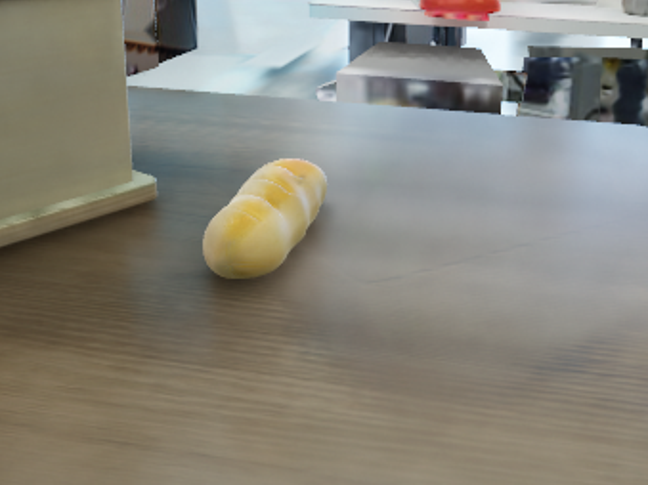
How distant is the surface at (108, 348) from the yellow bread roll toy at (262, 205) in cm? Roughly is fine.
9 cm
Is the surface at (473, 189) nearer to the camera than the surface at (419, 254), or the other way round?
the surface at (419, 254)
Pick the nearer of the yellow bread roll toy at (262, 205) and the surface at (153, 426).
the surface at (153, 426)
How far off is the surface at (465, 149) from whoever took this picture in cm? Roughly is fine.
54 cm
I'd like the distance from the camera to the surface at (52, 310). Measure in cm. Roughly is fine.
36 cm
